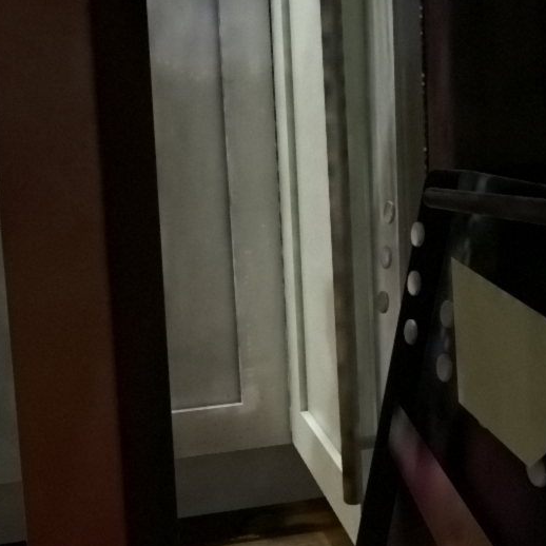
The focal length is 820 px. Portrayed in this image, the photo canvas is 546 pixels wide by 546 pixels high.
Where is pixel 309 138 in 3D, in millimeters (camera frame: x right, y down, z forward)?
(37, -138, 841)

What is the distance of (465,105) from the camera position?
50.1 cm

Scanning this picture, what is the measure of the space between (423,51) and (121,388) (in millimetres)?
300

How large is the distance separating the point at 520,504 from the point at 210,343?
670mm

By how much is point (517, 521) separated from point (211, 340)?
26.32 inches

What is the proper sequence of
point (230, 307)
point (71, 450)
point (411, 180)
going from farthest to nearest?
point (230, 307), point (411, 180), point (71, 450)

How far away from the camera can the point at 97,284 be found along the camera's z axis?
45.2cm

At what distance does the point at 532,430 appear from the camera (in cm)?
30.6

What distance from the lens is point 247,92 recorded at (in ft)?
3.06

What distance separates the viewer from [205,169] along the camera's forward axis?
0.95m

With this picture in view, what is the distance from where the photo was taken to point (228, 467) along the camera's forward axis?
1101 mm

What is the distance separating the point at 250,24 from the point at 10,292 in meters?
0.54

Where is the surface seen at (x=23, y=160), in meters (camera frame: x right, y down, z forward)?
(-0.141, -0.064, 0.467)

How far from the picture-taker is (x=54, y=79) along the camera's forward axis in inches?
17.53

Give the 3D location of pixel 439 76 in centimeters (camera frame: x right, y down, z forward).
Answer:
(11.0, -13.0, 53.7)

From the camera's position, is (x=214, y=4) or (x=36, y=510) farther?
(x=214, y=4)

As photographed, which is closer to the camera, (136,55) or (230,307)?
(136,55)

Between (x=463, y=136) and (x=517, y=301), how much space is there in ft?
0.74

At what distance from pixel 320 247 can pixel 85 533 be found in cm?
41.8

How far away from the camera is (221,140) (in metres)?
0.94

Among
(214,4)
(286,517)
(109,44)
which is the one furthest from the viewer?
(286,517)

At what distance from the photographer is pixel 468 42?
1.602ft

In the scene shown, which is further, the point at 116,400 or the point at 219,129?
the point at 219,129
